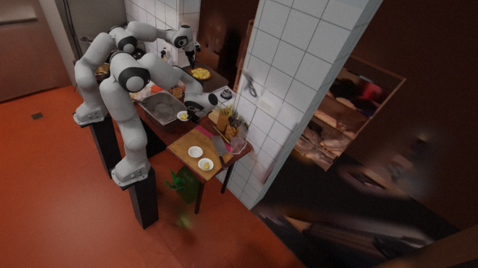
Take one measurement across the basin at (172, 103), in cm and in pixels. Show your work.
Actual span: about 32.4 cm
Opposite edges: (154, 93), (175, 128)
Apparent span = sqrt((175 - 154)^2 + (128 - 93)^2) = 41 px
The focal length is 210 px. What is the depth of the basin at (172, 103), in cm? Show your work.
Depth = focal length * actual span / apparent span = 210 * 32.4 / 41 = 166.0 cm
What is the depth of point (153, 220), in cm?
176.8
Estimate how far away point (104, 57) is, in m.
1.307
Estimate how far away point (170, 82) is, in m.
0.960
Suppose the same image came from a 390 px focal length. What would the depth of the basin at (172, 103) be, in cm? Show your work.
Depth = focal length * actual span / apparent span = 390 * 32.4 / 41 = 308.2 cm
